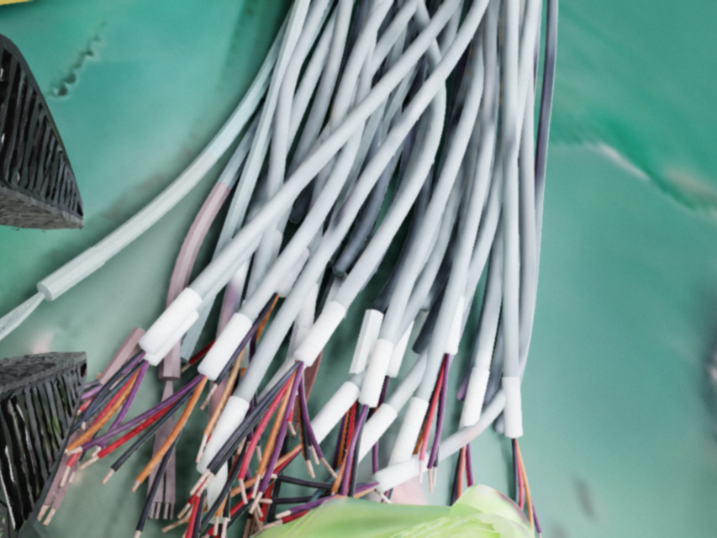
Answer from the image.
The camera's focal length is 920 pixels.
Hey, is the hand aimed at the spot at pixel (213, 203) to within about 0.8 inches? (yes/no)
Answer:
no
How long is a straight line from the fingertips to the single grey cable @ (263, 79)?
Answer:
approx 7.9 inches
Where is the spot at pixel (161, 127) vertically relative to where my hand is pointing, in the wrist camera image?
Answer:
Around 2.5 inches up, I think.
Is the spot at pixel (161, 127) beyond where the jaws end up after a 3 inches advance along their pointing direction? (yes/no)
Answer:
yes
